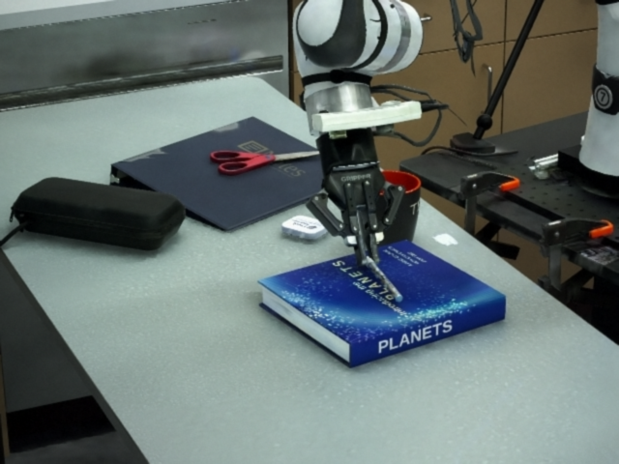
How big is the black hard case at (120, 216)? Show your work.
True size ≈ 23.7 cm
Edges: (15, 201), (180, 225)
Size in pixels = sqrt((180 - 15)^2 + (225 - 201)^2) = 167 px
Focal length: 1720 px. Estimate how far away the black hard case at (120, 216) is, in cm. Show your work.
Depth = focal length * true size / size in pixels = 1720 * 23.7 / 167 = 244.1 cm
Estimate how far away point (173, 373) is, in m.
2.039
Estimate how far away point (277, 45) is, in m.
3.235
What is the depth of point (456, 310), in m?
2.108
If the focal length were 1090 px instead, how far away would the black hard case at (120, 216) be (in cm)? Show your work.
Depth = focal length * true size / size in pixels = 1090 * 23.7 / 167 = 154.7 cm
